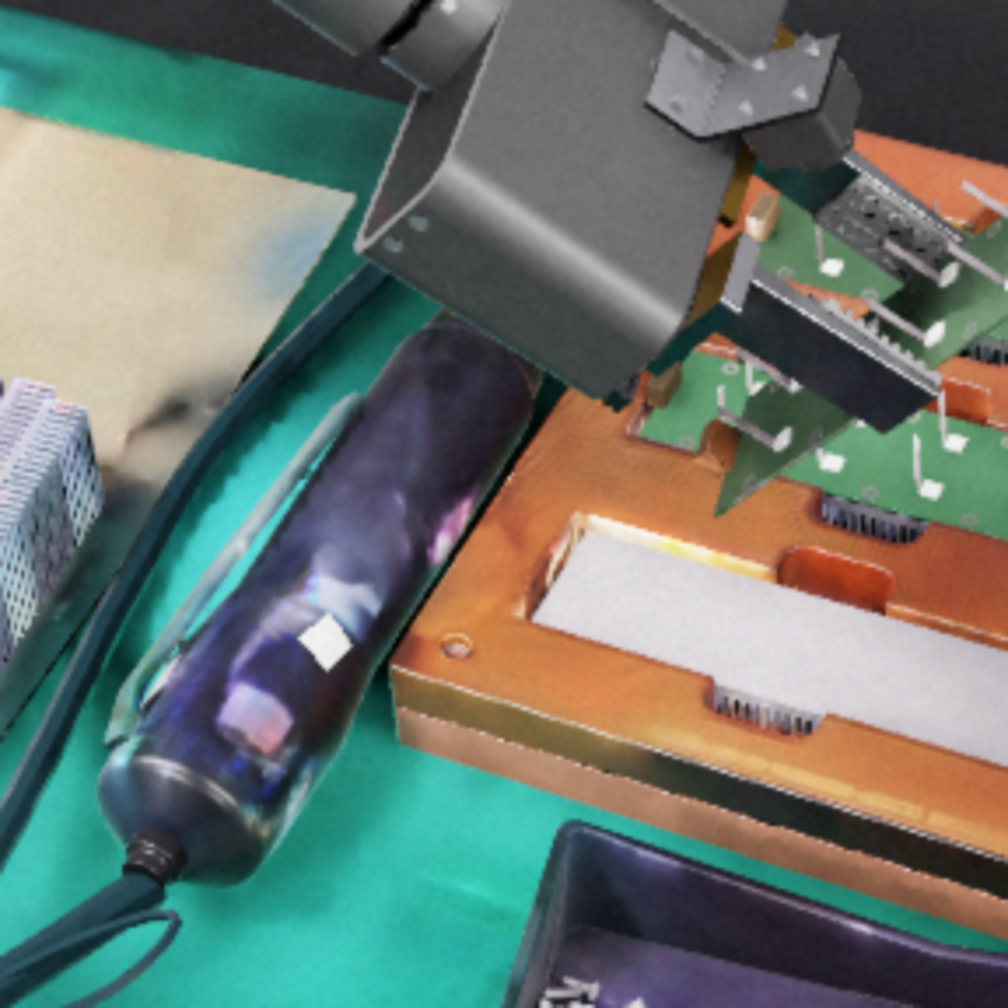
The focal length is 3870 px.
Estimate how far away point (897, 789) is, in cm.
111.8
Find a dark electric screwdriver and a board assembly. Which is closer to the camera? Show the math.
Dark electric screwdriver: at (351, 561), depth ≈ 117.9 cm
Board assembly: at (971, 306), depth ≈ 100.5 cm
Depths: 100.5 < 117.9
Closer to the camera: board assembly
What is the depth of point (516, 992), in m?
1.074
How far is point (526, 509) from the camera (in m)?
1.210
